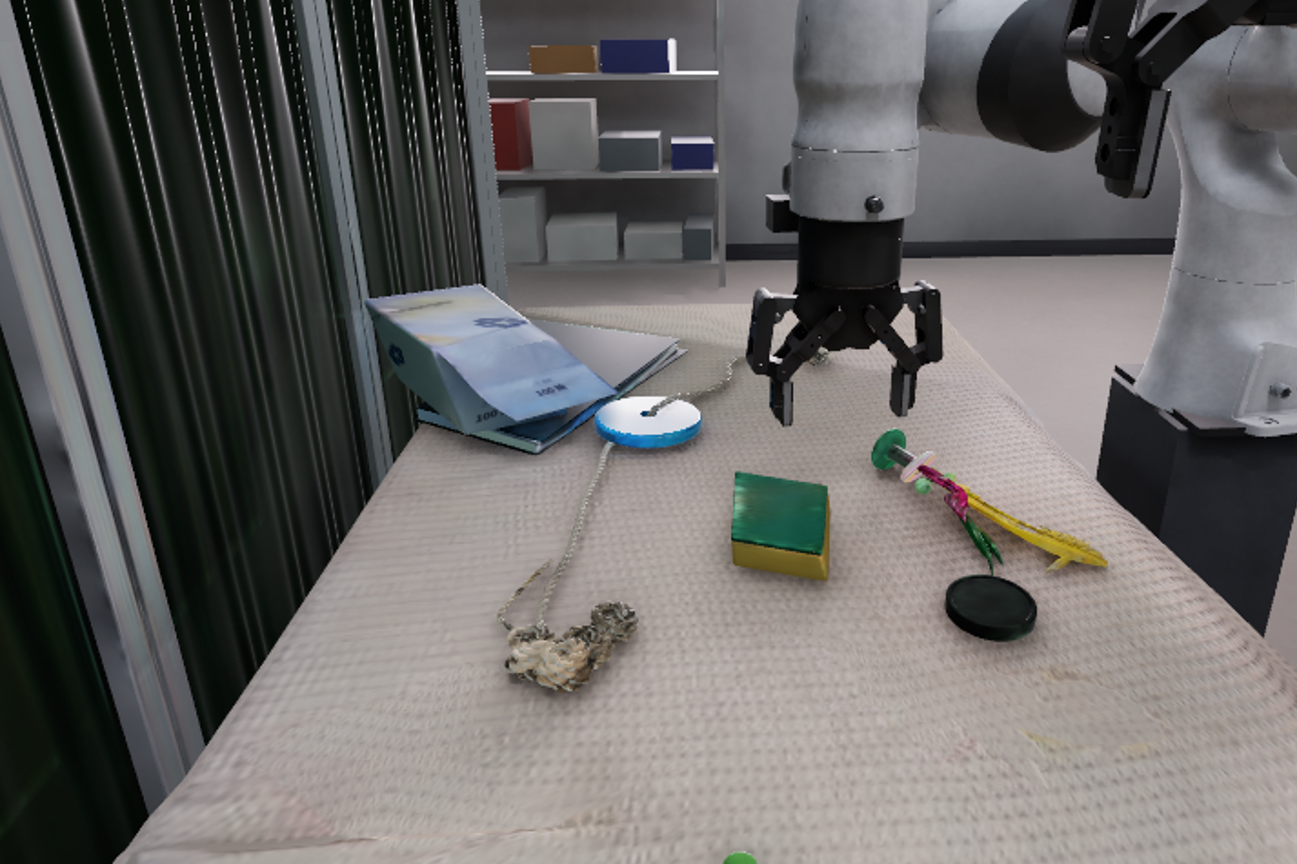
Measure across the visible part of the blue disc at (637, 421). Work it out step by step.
Actual size ≈ 10.2 cm
Edges: (594, 421), (702, 421)
Size in the image = 702 - 594 = 108 px
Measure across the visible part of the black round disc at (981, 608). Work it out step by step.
Actual size ≈ 5.9 cm
Edges: (946, 608), (1036, 608)
Size in the image = 1036 - 946 = 90 px
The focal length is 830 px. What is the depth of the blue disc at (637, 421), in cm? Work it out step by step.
Distance = focal length * actual size / size in the image = 830 * 10.2 / 108 = 78.4 cm
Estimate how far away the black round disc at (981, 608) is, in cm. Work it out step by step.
Distance = focal length * actual size / size in the image = 830 * 5.9 / 90 = 54.4 cm
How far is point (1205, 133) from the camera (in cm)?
80.1
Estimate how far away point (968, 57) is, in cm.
53.1
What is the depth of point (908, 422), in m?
0.83
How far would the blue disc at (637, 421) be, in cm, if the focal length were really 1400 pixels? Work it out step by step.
Distance = focal length * actual size / size in the image = 1400 * 10.2 / 108 = 132.2 cm
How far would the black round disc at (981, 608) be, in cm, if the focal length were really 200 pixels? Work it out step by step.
Distance = focal length * actual size / size in the image = 200 * 5.9 / 90 = 13.1 cm
